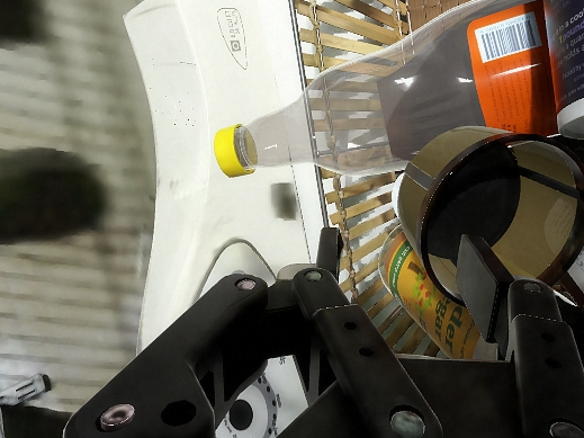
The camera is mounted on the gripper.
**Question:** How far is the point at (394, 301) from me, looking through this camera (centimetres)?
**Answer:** It's roughly 42.1 centimeters from the lens.

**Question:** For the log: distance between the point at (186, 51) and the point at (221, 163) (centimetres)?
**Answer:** Straight line: 19.5 centimeters.

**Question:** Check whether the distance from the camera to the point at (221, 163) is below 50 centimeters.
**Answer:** Yes.

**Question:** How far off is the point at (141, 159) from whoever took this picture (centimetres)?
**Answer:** The depth is 73.2 centimeters.

